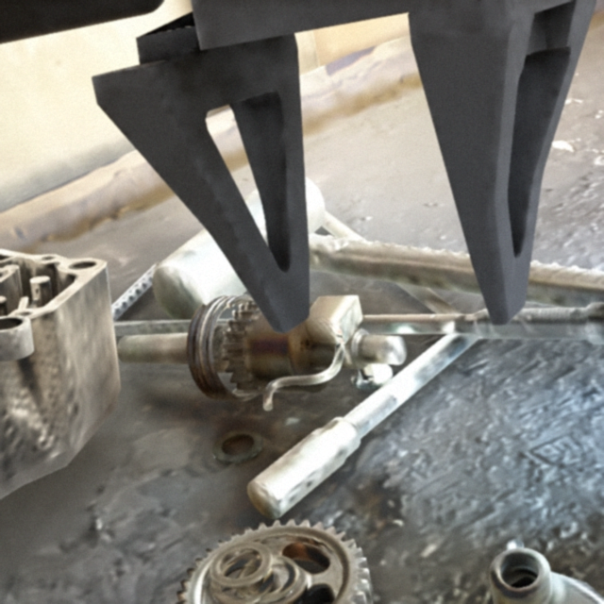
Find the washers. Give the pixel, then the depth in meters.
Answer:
[262, 598], 0.402 meters

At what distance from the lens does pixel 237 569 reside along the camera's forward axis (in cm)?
41.7

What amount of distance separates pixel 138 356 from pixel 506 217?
316mm

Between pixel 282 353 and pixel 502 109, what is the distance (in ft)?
0.872

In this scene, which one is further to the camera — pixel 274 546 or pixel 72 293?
pixel 72 293

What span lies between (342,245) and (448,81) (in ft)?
1.116

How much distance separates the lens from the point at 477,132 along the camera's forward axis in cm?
24.6

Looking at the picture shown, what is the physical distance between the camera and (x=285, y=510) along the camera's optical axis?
17.87 inches

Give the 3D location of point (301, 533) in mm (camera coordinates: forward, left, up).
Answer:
(429, 0, -82)

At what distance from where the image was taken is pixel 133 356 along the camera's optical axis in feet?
1.828

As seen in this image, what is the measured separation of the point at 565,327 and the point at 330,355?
0.098 meters

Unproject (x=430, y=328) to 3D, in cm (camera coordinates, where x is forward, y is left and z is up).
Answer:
(52.7, -5.6, -1.2)

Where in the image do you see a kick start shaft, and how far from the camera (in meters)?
(305, 352), 0.503 meters

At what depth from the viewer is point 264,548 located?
42.0cm

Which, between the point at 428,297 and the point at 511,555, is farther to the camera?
the point at 428,297

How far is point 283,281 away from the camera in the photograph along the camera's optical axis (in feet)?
1.010

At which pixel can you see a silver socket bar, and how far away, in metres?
(325, 450), 0.467 metres

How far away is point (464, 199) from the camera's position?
0.258m

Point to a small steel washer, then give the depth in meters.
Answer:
[248,580], 0.407 meters

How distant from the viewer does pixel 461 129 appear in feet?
0.811

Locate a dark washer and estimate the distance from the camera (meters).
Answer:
(252,453), 0.497 meters

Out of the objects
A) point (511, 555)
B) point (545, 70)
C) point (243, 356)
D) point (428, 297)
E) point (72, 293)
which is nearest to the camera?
point (545, 70)
